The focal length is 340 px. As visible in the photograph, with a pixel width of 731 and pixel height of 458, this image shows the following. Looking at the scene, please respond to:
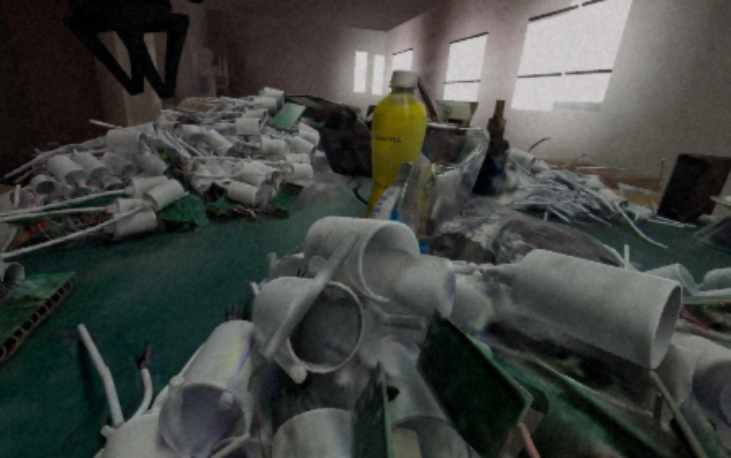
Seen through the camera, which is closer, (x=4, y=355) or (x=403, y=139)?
(x=4, y=355)

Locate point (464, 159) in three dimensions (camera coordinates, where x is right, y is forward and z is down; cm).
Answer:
(14.0, 48.5, -9.9)

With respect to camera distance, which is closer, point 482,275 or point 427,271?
point 427,271

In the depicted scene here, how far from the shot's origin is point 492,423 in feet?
0.238

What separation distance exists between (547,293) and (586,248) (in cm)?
29.1

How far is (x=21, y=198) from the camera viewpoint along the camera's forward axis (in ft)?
1.249

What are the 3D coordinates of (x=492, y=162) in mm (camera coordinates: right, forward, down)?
(250, 682, -132)

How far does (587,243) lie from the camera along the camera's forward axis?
370mm

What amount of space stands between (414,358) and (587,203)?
2.033 ft

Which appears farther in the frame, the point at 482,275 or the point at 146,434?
the point at 482,275

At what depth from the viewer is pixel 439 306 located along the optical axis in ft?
0.378

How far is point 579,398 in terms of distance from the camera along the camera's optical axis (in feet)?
0.348

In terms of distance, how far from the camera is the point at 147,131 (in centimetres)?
46.7

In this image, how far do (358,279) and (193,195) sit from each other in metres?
0.435

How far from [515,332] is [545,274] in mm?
34

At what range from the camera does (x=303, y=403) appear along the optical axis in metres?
0.105

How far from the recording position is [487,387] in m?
0.078

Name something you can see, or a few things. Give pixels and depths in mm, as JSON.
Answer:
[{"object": "dark box", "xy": [702, 180], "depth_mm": 597}]
